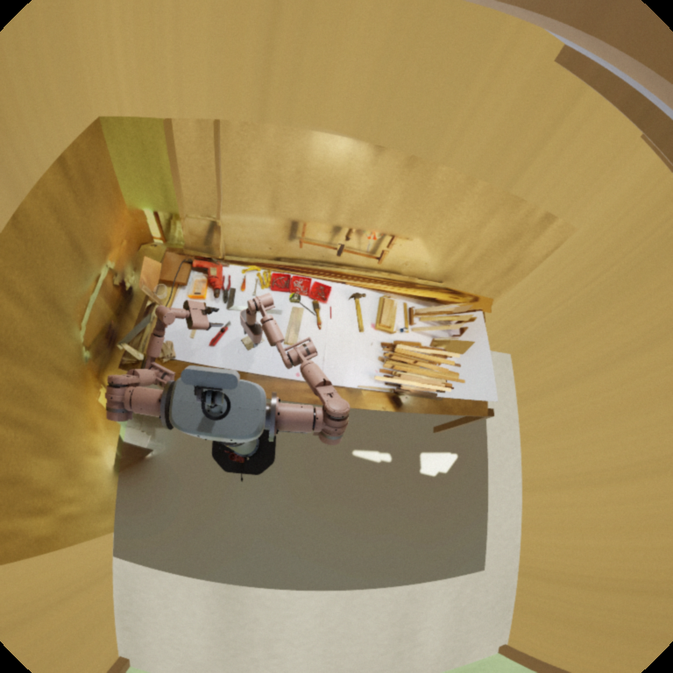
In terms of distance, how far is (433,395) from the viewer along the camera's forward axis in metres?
1.693

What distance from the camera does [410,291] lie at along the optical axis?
194.9 centimetres

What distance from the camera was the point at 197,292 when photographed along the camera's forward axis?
161.0cm

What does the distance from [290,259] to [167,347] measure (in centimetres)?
86.4

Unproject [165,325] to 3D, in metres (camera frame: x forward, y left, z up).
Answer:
(1.184, 0.722, 0.046)

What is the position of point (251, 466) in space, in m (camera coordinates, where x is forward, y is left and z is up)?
(1.963, 0.578, -0.890)

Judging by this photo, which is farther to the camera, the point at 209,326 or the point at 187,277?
the point at 187,277

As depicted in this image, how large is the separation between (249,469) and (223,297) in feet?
3.814

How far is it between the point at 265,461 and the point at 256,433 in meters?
1.286

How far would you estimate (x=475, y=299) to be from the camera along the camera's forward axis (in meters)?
2.029

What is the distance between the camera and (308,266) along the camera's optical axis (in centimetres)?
183.8

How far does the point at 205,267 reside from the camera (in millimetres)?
1663

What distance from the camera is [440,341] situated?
1.825 metres

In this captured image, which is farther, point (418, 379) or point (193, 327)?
point (418, 379)

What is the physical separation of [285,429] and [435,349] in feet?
3.798

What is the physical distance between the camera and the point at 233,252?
175.0cm

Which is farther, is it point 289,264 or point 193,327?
point 289,264
